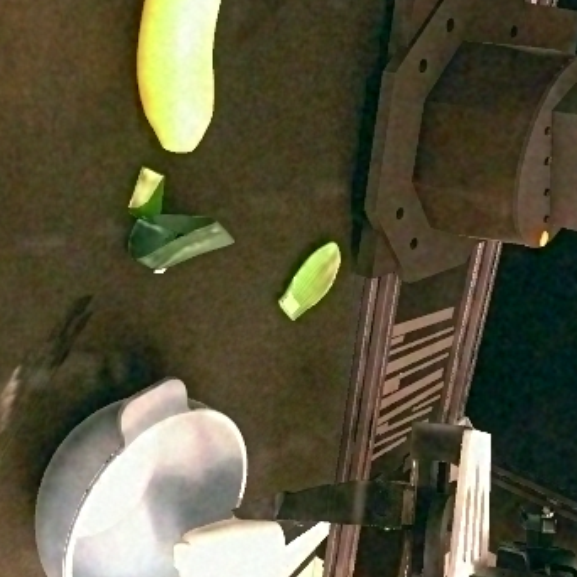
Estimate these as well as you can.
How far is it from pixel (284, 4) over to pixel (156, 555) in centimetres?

approx 31.4 centimeters

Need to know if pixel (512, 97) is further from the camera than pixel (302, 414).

Nope

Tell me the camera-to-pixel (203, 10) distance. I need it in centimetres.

The camera is 32.5 centimeters from pixel (203, 10).

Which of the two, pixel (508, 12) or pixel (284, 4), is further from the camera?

Pixel (508, 12), it's more distant.

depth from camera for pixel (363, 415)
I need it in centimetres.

It's roughly 59.4 centimeters from the lens.

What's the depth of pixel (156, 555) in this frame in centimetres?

Pixel (156, 555) sits about 42.5 centimeters away.

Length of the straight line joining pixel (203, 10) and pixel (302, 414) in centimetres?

~31.3 centimeters

